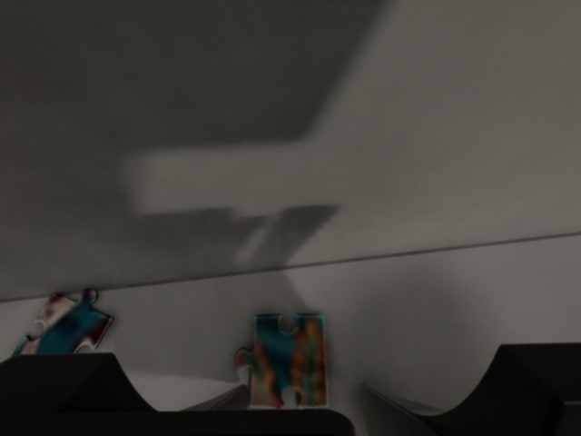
Question: how far apart point (1, 288) and point (180, 282)
A. 5.6 centimetres
B. 9.5 centimetres
C. 1.9 centimetres
D. 3.3 centimetres
Answer: B. 9.5 centimetres

Question: Given point (255, 360) and point (400, 144), return the one closer to the camera.
A. point (400, 144)
B. point (255, 360)
Answer: A. point (400, 144)

Question: Tell me the distance from the viewpoint to point (413, 105).
A. 6.1 centimetres
B. 3.4 centimetres
Answer: A. 6.1 centimetres

Question: Order point (563, 372) and point (180, 282) by distance to the camera: which is closest?
A. point (563, 372)
B. point (180, 282)
Answer: A. point (563, 372)

Question: Give me the range from the camera to point (239, 250).
A. 6.9 centimetres
B. 4.9 centimetres
C. 9.8 centimetres
D. 14.0 centimetres
Answer: D. 14.0 centimetres

Question: Depth reading at point (1, 288)?
A. 5.4 centimetres
B. 9.1 centimetres
C. 26.0 centimetres
D. 15.4 centimetres
Answer: D. 15.4 centimetres

